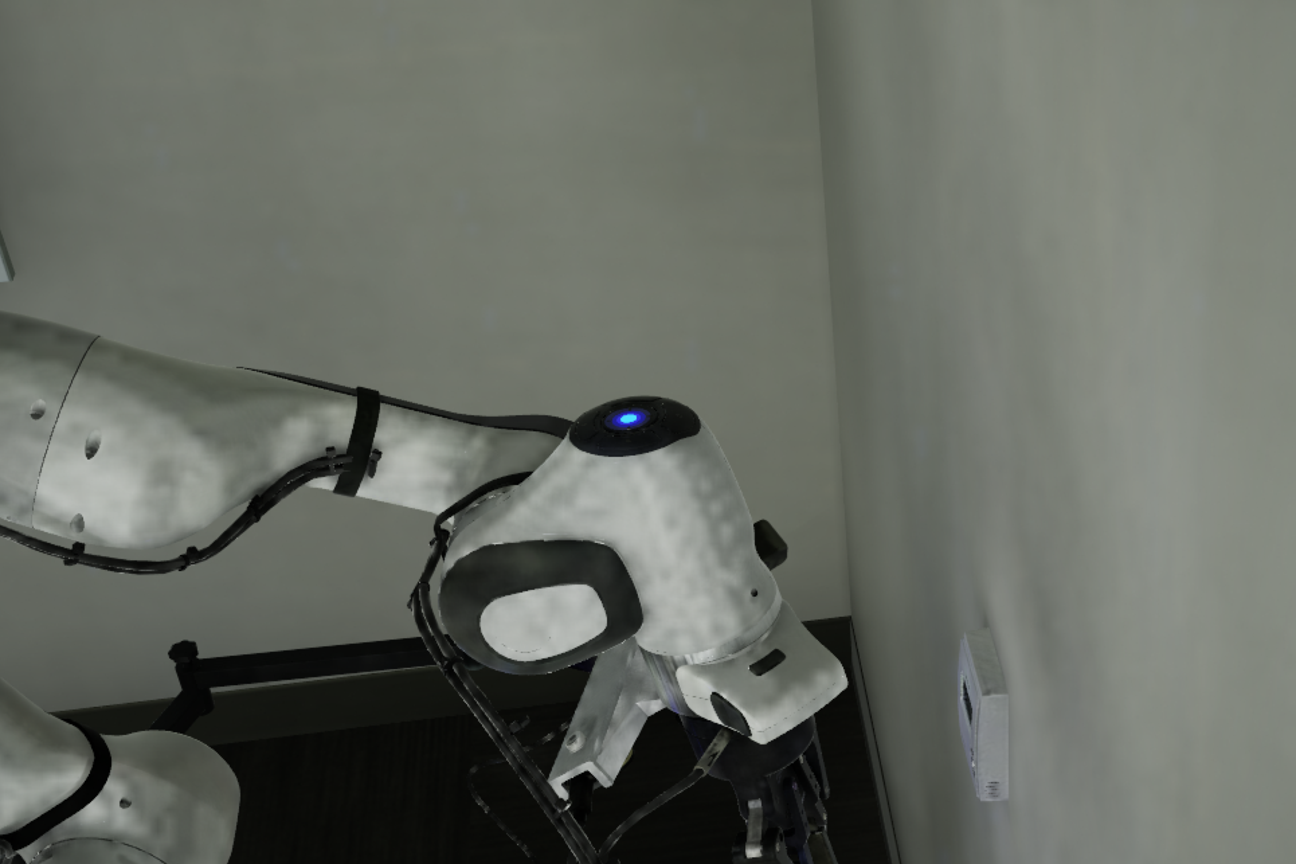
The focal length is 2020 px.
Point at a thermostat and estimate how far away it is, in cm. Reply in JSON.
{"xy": [975, 703], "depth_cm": 156.5}
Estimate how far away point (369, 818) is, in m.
3.066
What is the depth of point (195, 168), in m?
2.641
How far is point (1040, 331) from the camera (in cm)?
122.4
